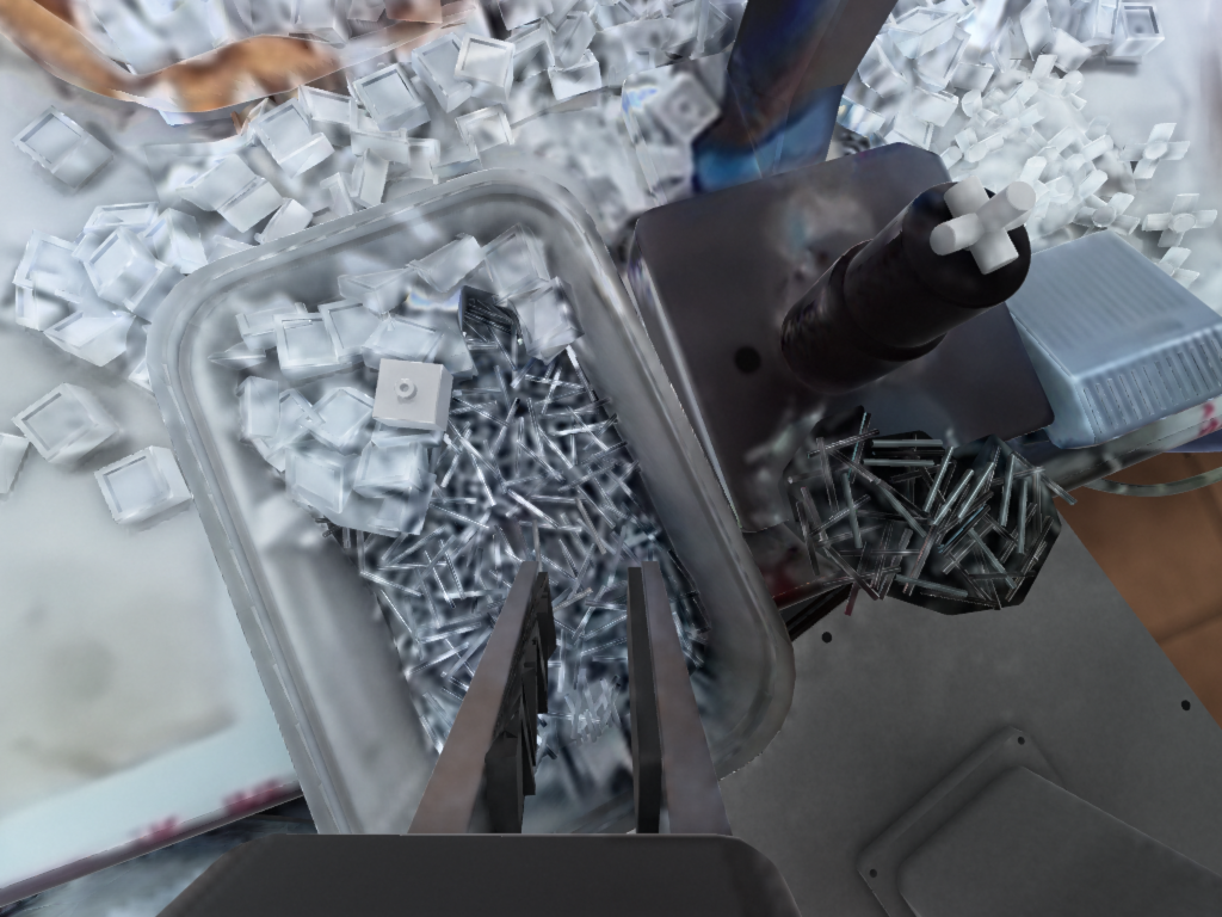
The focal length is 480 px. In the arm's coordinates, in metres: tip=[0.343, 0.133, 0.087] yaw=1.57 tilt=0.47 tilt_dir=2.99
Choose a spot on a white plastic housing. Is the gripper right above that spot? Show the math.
White plastic housing: at (51, 432)
Spot straight below the gripper: (584, 572)
Offset right in the image ≈ -0.185 m
Offset up in the image ≈ 0.049 m
Image right, in the arm's axes = (cos(yaw), sin(yaw)) = (cos(1.57), sin(1.57)) = (0.001, 1.000)
Image up, in the arm's axes = (-sin(yaw), cos(yaw)) = (-1.000, 0.001)
Move = offset right × image right + offset up × image up = -0.185 × (0.001, 1.000) + 0.049 × (-1.000, 0.001) = (-0.049, -0.185) m
New position = tip + move = (0.343, 0.133) + (-0.049, -0.185) = (0.294, -0.052) m
Length of the move = √((-0.049)² + (-0.185)²) = 0.191 m
Lined up (within 0.02 m)? 0.191 ≥ 0.02, so no
